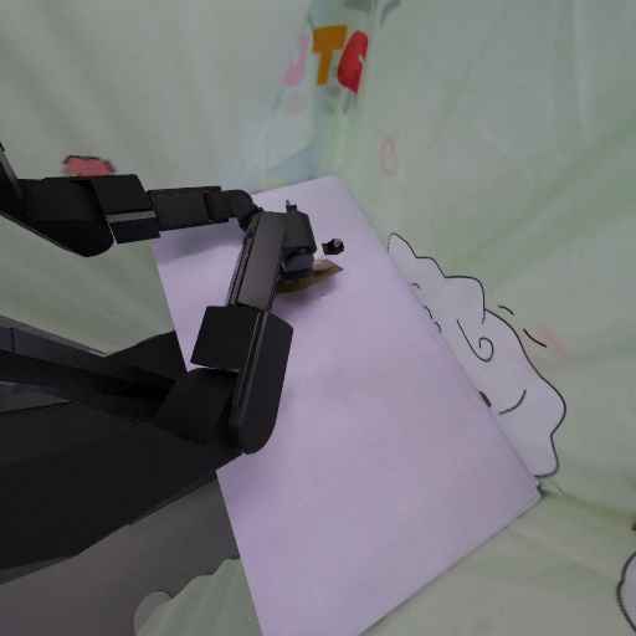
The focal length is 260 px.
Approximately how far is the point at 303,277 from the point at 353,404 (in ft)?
0.992

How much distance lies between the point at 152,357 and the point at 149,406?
424mm

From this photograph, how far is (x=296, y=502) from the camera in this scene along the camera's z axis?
1.633 feet

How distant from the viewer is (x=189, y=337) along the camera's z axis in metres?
0.597

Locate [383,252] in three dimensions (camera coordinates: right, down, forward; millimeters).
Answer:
(188, -188, 738)

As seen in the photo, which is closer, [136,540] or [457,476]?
[457,476]

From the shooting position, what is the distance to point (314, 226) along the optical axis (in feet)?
2.459

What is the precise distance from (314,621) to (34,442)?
22.09 inches

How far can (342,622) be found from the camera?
1.445ft

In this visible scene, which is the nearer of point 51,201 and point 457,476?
point 51,201

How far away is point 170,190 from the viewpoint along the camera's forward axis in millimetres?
517

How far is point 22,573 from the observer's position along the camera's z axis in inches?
5.54

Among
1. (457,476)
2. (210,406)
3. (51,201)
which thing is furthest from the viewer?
(457,476)

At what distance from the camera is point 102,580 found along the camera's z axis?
968mm

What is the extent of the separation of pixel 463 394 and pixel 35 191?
905 millimetres

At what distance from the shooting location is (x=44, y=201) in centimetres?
40.6

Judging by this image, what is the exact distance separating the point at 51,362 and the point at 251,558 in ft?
1.620

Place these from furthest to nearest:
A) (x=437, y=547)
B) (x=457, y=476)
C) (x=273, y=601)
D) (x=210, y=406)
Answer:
(x=457, y=476)
(x=437, y=547)
(x=273, y=601)
(x=210, y=406)

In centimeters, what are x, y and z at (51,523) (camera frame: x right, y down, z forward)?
(-15.1, 11.6, 14.5)

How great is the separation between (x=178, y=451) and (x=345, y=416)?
40.2 cm

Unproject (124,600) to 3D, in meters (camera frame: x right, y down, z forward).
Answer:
(-0.721, 1.055, 0.954)

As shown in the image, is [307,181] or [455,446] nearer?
[455,446]

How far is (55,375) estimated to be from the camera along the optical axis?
19.03 inches
